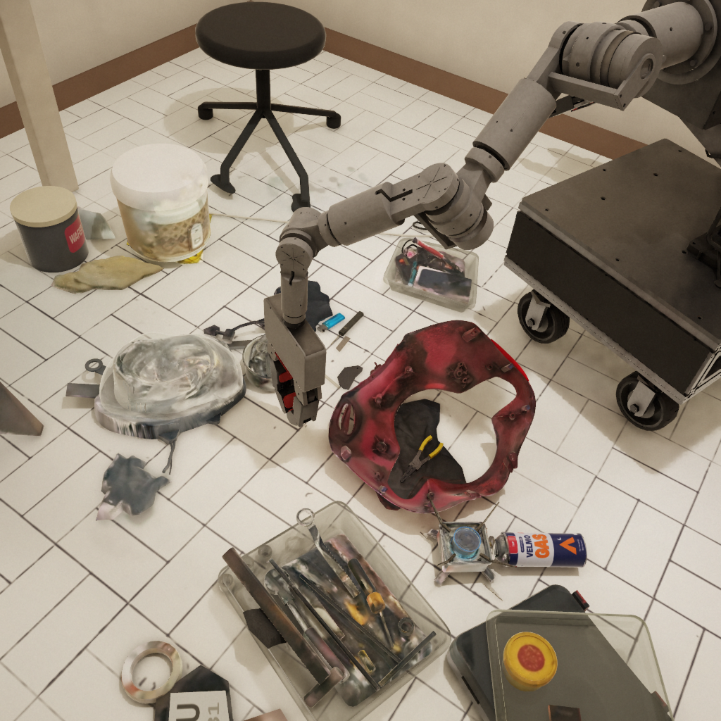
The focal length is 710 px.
### Depth check: which is nearer the camera, the seat @ (266, 38) or the red plastic fairing @ (451, 367)?
red plastic fairing

### the depth at the spot at pixel (262, 324)? (Unit: feet) Roughly is fine.
6

### What is the direct line distance between the spot at pixel (8, 291) and the red plastic fairing @ (451, 367)? (Unit: feet) Roughly is fine.
4

### Estimate how far the seat @ (266, 38) lies from the round white-lidded container @ (166, 225) in the physical scene. (Unit: feet) Roughly is fine.
2

### How far do you reckon the spot at pixel (176, 243) is from the spot at pixel (469, 642)? (Unit: feet) Roughly is fine.
4

### Is the round white-lidded container @ (166, 225) at less than 3 ft from the camera? (Y/N)
N

### depth check: the spot at pixel (469, 642) vs the spot at pixel (411, 7), which is farther
spot at pixel (411, 7)

### Of the spot at pixel (201, 12) and the spot at pixel (176, 243), which one is farther from the camera?
spot at pixel (201, 12)

